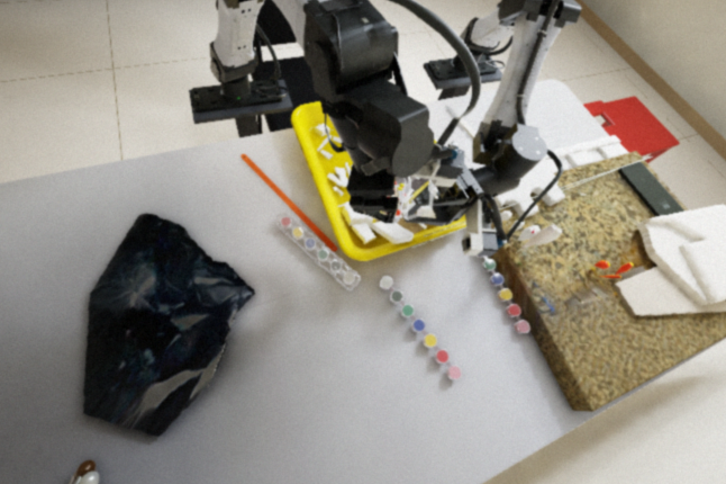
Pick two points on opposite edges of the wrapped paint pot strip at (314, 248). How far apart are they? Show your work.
Physical size ≈ 20.4 cm
Edges: (277, 215), (356, 284)
Size in the image = √((356 − 277)² + (284 − 215)²) = 105 px
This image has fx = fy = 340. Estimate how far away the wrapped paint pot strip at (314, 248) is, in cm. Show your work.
Depth = focal length × physical size ÷ size in the image = 340 × 20.4 ÷ 105 = 66.1 cm
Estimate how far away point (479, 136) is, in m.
0.628
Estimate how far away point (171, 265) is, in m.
0.602
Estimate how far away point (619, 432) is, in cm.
71.0
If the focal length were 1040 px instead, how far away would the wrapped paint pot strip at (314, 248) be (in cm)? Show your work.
Depth = focal length × physical size ÷ size in the image = 1040 × 20.4 ÷ 105 = 202.1 cm
